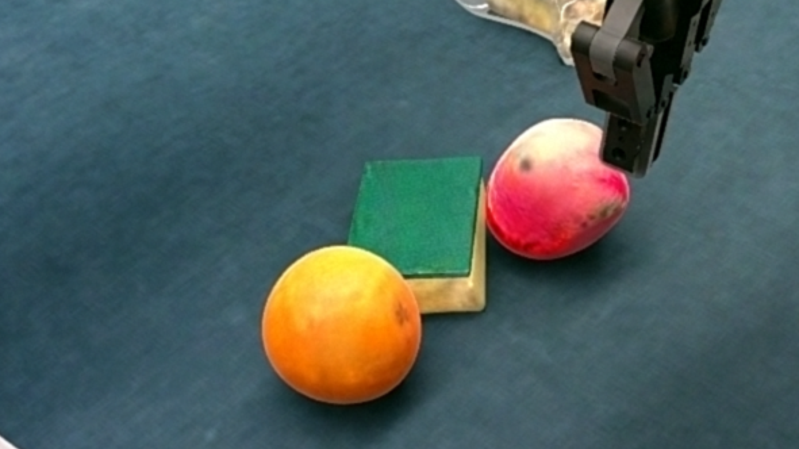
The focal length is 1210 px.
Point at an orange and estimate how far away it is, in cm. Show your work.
Position in the image: (333, 300)
Endpoints: (271, 290), (413, 361)
Apparent size = sqrt((413 - 271)^2 + (361 - 290)^2) = 159 px
True size: about 7.5 cm
Distance = focal length * true size / apparent size = 1210 * 7.5 / 159 = 57.1 cm
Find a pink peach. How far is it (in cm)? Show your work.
Position in the image: (538, 206)
Endpoints: (523, 134), (581, 249)
Apparent size = sqrt((581 - 523)^2 + (249 - 134)^2) = 129 px
True size: about 7.0 cm
Distance = focal length * true size / apparent size = 1210 * 7.0 / 129 = 65.7 cm
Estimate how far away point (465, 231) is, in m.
0.65
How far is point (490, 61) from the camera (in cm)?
83.1
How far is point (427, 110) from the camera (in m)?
0.79
